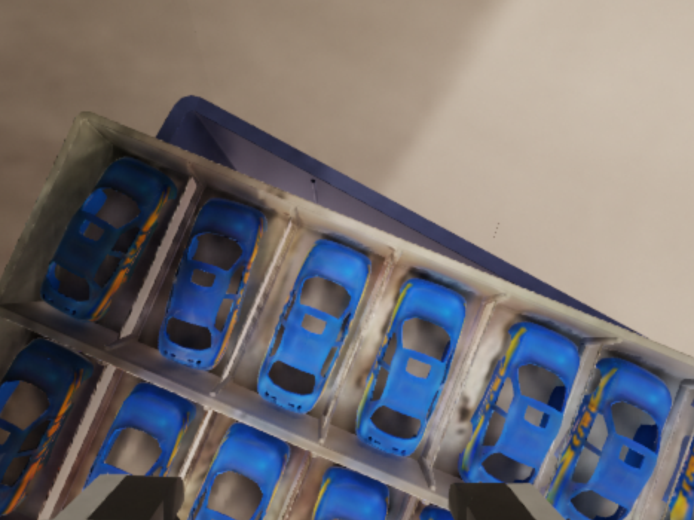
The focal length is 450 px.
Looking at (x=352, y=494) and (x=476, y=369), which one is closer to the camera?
(x=352, y=494)

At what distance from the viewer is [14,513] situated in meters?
0.33

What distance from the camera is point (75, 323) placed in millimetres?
325

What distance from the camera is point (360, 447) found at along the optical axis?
32.1cm

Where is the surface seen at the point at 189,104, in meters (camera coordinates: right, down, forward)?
(-0.128, -0.126, 0.362)

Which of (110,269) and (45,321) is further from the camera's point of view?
(110,269)

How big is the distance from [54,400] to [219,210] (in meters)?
0.18

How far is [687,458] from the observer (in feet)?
1.11

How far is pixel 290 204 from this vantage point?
0.32 m

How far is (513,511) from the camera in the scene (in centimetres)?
7.4

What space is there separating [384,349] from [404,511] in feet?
0.41

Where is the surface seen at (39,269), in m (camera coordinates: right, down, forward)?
(-0.229, 0.007, 0.325)

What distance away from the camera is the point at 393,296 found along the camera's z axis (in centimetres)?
35.0

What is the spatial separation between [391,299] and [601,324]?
0.14 metres

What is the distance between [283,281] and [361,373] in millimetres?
93

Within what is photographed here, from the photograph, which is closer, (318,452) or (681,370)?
(318,452)

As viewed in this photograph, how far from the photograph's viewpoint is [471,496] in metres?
0.08

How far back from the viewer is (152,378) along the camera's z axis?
0.30 m

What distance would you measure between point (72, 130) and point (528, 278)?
1.168 ft

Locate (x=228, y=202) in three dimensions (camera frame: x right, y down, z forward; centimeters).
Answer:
(-8.9, -4.3, 33.4)

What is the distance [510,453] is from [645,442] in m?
0.11
